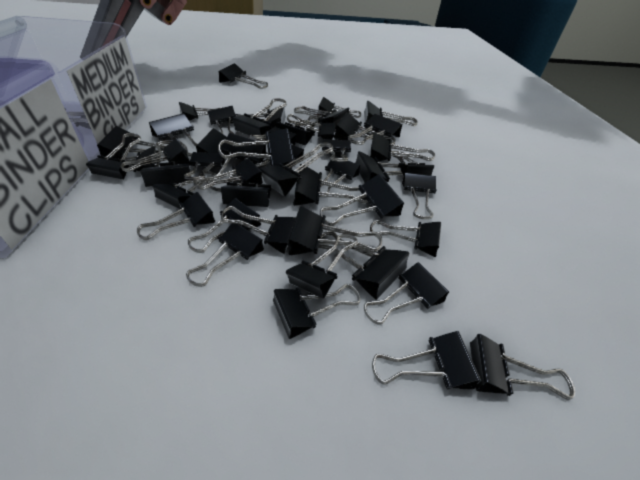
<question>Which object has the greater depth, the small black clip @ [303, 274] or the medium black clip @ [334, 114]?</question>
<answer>The medium black clip</answer>
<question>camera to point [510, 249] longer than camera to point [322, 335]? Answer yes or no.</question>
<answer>Yes</answer>
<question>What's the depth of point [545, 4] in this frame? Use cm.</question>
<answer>106.4 centimetres</answer>
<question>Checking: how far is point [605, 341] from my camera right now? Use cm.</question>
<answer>13.8 centimetres</answer>
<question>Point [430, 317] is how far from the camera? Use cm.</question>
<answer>14.1 centimetres</answer>
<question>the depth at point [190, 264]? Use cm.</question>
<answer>15.4 centimetres</answer>
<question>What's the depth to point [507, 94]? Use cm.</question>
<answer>34.4 centimetres</answer>
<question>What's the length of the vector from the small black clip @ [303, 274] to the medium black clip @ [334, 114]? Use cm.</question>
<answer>16.0 centimetres</answer>
